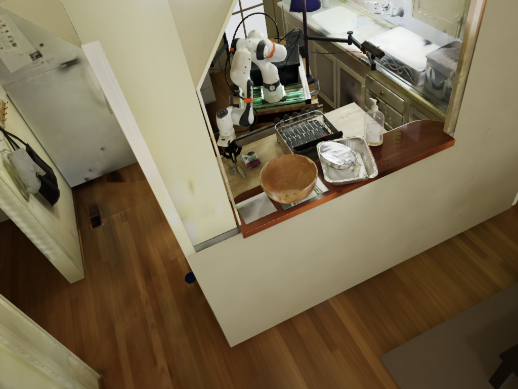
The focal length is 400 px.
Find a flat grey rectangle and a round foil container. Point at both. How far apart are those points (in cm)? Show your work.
Flat grey rectangle: pixel (252, 205), depth ~ 200.5 cm
Round foil container: pixel (330, 153), depth ~ 205.2 cm
Offset in the image plane ~ 47.5 cm
Depth offset = 205.2 - 200.5 = 4.7 cm
Total distance = sqrt(offset in the image plane**2 + depth offset**2) = sqrt(47.5**2 + 4.7**2) = 47.7 cm
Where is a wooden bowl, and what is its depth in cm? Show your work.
Position in the image: (289, 185)
Edge pixels: (259, 178), (317, 178)
Size in the image = 317 - 259 = 58 px
Actual size ~ 28.2 cm
Distance from the camera = focal length * actual size / size in the image = 400 * 28.2 / 58 = 194.5 cm
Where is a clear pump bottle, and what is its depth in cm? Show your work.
Position in the image: (371, 119)
Edge pixels: (363, 127), (383, 128)
Size in the image = sqrt((383 - 363)**2 + (128 - 127)**2) = 20 px
Actual size ~ 10.1 cm
Distance from the camera = focal length * actual size / size in the image = 400 * 10.1 / 20 = 202.0 cm
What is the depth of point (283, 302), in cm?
255.0
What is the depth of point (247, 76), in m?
2.248
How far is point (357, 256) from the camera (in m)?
2.566
